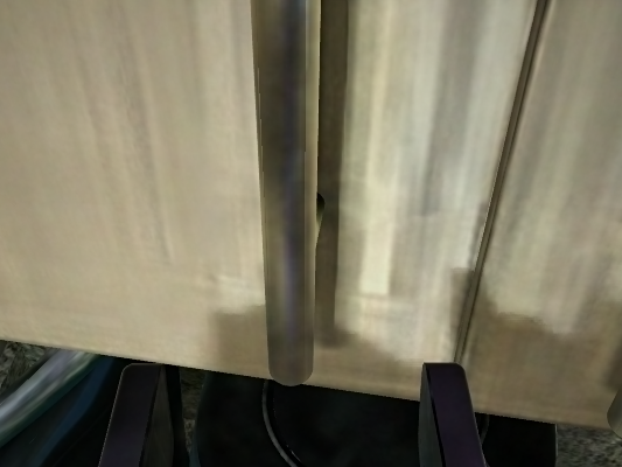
Query: Taking pixel x=435, y=381 as the closer one, how much farther is pixel x=391, y=323? A rough figure will do. Use a full sentence.
Result: Pixel x=391, y=323 is farther from the camera than pixel x=435, y=381 by 0.11 metres.
Query: Would you say pixel x=280, y=390 is behind pixel x=58, y=107, depth-wise, from the camera's view?
Result: Yes
Query: farther from camera: pixel x=30, y=140 or pixel x=218, y=429? Use a full sentence.
Result: Seen from the camera, of pixel x=30, y=140 and pixel x=218, y=429 the further one is pixel x=218, y=429.
Query: From where this photo was taken, how far away is pixel x=106, y=71? A rough figure will do. Use a full sentence.
Result: The camera sees pixel x=106, y=71 at a depth of 0.20 metres.
Query: How far is it from pixel x=391, y=323 over to pixel x=280, y=390? A rough figure will do. Use a full sentence.
Result: The direct distance between pixel x=391, y=323 and pixel x=280, y=390 works out to 0.33 metres.
Query: Please give distance of pixel x=30, y=140 from pixel x=435, y=381. A rough figure will do. Use a full sentence.
Result: The straight-line distance between pixel x=30, y=140 and pixel x=435, y=381 is 0.13 metres.
Query: In three-dimensional space, how far apart are pixel x=106, y=71 and pixel x=218, y=429? A rough figure will do. Use a full sentence.
Result: The segment joining pixel x=106, y=71 and pixel x=218, y=429 has a length of 0.41 metres.
